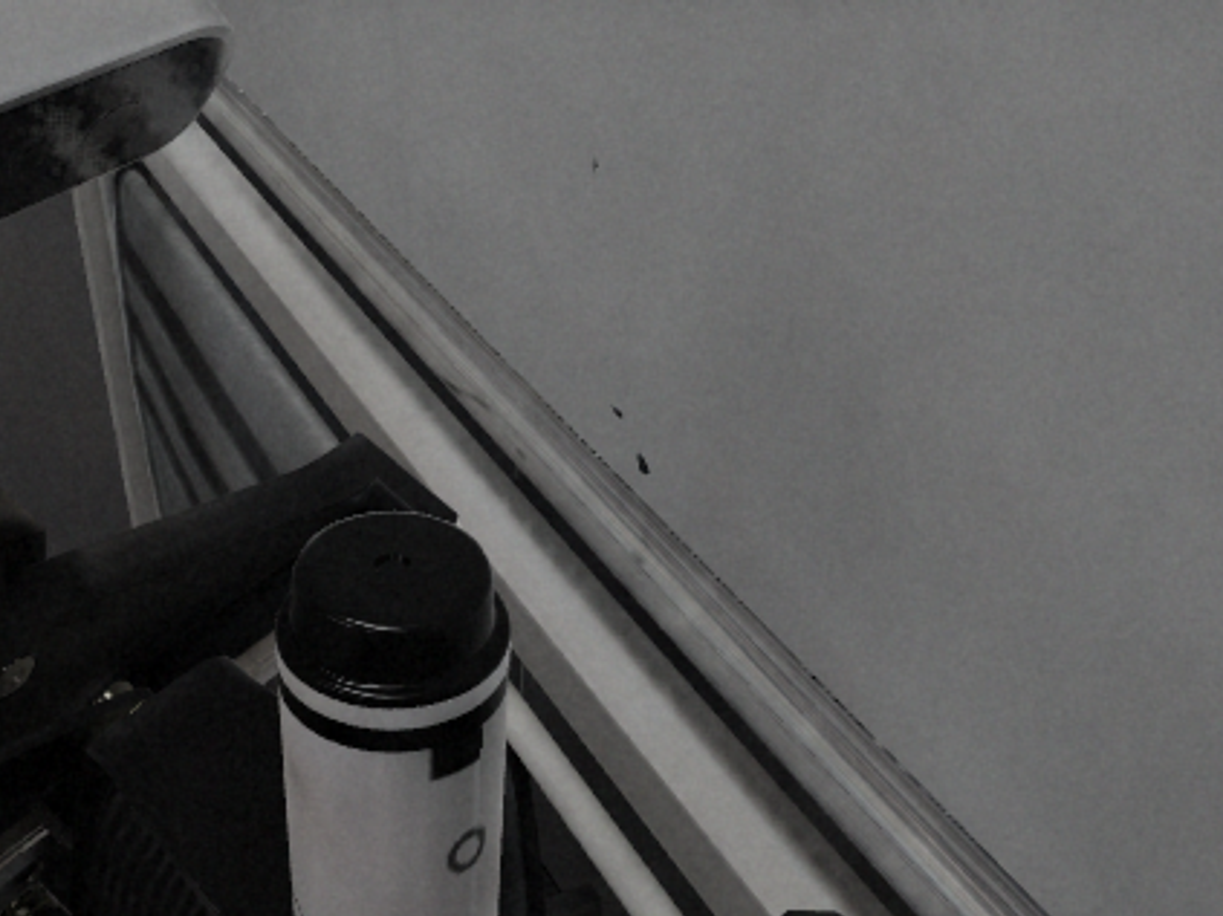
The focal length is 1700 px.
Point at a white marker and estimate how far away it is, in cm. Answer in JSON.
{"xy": [406, 804], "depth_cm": 10.9}
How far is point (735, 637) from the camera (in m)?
0.302
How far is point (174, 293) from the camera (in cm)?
69.4
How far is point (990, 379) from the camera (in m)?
0.217
